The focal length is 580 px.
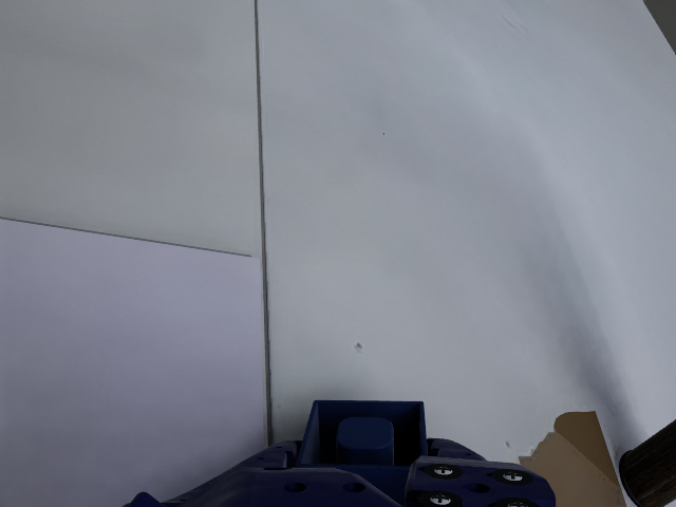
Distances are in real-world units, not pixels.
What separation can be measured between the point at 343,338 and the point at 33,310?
0.330 feet

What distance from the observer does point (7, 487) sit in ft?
0.46

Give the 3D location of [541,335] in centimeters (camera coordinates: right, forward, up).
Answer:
(9.0, 25.5, -3.6)

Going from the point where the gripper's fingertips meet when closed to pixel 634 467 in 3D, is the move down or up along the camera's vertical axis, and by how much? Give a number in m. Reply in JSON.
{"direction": "down", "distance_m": 0.029}

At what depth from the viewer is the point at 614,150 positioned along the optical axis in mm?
380

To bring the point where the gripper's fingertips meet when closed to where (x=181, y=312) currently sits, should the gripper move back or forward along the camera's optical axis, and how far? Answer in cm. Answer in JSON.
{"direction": "forward", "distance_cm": 2.3}

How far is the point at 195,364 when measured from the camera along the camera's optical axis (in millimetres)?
177

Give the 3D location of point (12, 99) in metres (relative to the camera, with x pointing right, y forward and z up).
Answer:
(-0.113, 0.201, 0.054)

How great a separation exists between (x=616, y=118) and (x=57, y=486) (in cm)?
40.5

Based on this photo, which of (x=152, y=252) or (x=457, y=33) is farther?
(x=457, y=33)

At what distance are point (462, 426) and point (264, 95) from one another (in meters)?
0.16

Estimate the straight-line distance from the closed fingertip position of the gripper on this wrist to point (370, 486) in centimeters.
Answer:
8.4

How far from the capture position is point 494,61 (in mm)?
372

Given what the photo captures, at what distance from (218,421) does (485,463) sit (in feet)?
0.32

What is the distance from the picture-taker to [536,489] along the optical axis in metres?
0.08

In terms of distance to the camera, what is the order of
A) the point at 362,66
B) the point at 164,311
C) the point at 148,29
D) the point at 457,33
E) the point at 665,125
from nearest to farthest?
the point at 164,311 → the point at 148,29 → the point at 362,66 → the point at 457,33 → the point at 665,125

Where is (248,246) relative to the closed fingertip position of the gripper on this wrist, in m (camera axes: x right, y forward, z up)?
(-0.040, 0.051, 0.057)

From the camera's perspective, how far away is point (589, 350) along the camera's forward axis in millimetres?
264

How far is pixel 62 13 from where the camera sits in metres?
0.23

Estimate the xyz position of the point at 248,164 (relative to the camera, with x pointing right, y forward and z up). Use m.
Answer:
(-0.036, 0.233, 0.036)

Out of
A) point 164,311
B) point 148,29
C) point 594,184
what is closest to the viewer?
point 164,311

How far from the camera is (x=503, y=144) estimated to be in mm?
324

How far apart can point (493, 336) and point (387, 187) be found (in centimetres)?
8.0

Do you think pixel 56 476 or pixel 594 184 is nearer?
pixel 56 476

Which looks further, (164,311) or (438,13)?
(438,13)

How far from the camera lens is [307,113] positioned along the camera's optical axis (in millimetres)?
265

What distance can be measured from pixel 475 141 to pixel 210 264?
179mm
